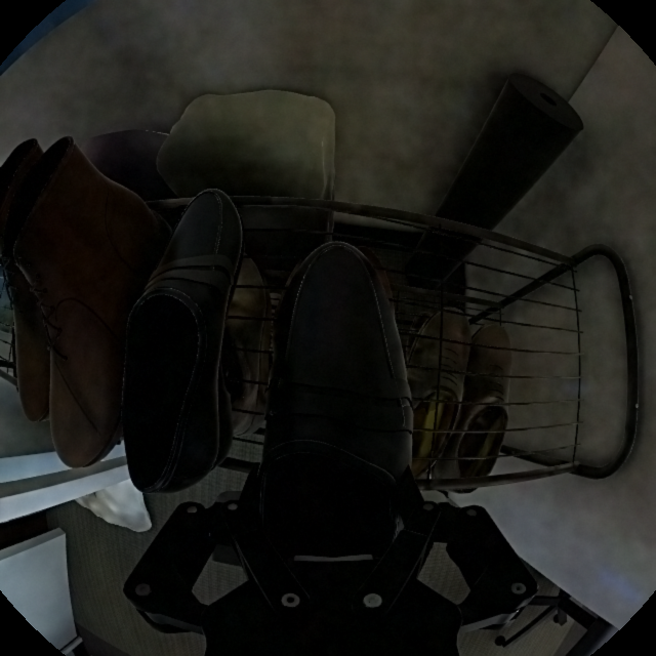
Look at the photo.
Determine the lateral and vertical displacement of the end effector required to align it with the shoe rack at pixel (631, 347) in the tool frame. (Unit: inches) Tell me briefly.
You'd move 12.6 inches to the right and 2.5 inches up.
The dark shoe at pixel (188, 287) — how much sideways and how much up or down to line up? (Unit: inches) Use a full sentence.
The lateral and vertical move bringing the gripper in line with the dark shoe at pixel (188, 287) is 4.2 inches to the left and 4.4 inches up.
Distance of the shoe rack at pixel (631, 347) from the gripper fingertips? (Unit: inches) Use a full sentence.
From the end effector fingertips to the shoe rack at pixel (631, 347) it is 12.9 inches.
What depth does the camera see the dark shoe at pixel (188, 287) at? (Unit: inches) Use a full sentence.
The camera sees the dark shoe at pixel (188, 287) at a depth of 7.7 inches.
